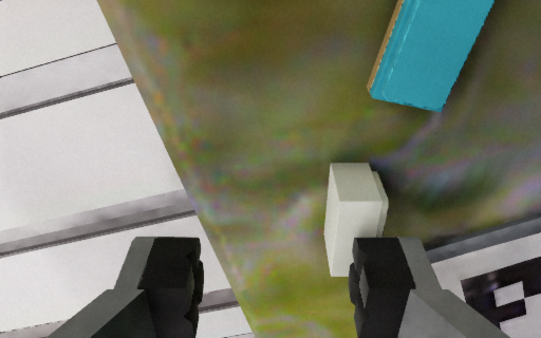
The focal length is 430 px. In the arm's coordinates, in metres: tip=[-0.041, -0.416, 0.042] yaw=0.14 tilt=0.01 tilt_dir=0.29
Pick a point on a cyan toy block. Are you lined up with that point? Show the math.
Cyan toy block: pixel (435, 64)
Where the gripper would land: (275, 215)
Offset right in the picture ~ 0.031 m
Offset up in the picture ~ 0.046 m
Picture right, in the arm's axes = (cos(yaw), sin(yaw)) = (cos(0.14), sin(0.14)) = (0.990, 0.140)
Picture up, in the arm's axes = (-sin(yaw), cos(yaw)) = (-0.140, 0.990)
Move = offset right * picture right + offset up * picture up = 0.031 * (0.990, 0.140) + 0.046 * (-0.140, 0.990) = (0.024, 0.050) m
Goal = tip + move = (-0.041, -0.416) + (0.024, 0.050) = (-0.017, -0.366) m
Distance to move = sqrt(0.024**2 + 0.050**2) = 0.055 m
Lined up (within 0.02 m)? 0.055 >= 0.02, so no
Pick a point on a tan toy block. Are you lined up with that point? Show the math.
Tan toy block: pixel (398, 8)
Where the gripper would land: (275, 215)
Offset right in the picture ~ 0.023 m
Offset up in the picture ~ 0.055 m
Picture right, in the arm's axes = (cos(yaw), sin(yaw)) = (cos(0.14), sin(0.14)) = (0.990, 0.140)
Picture up, in the arm's axes = (-sin(yaw), cos(yaw)) = (-0.140, 0.990)
Move = offset right * picture right + offset up * picture up = 0.023 * (0.990, 0.140) + 0.055 * (-0.140, 0.990) = (0.015, 0.058) m
Goal = tip + move = (-0.041, -0.416) + (0.015, 0.058) = (-0.026, -0.358) m
Distance to move = sqrt(0.015**2 + 0.058**2) = 0.060 m
Lined up (within 0.02 m)? 0.060 >= 0.02, so no
